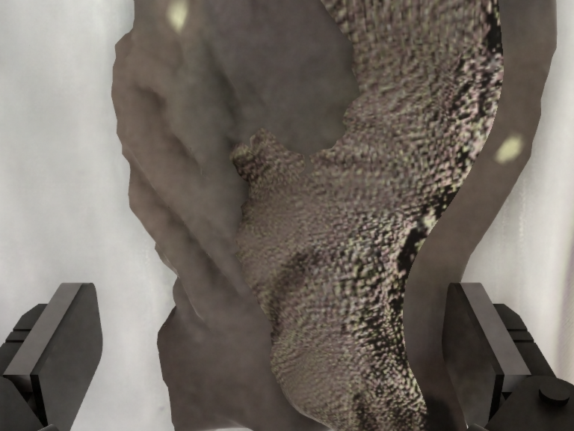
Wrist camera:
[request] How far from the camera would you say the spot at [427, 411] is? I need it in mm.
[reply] 165 millimetres
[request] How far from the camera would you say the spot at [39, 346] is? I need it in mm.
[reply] 127 millimetres
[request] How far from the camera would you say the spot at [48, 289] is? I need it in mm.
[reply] 198 millimetres
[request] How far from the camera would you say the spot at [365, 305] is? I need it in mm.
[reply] 154 millimetres
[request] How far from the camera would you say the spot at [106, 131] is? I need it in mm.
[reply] 191 millimetres
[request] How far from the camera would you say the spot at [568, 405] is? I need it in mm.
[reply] 109 millimetres
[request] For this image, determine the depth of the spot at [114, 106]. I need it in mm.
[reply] 153 millimetres
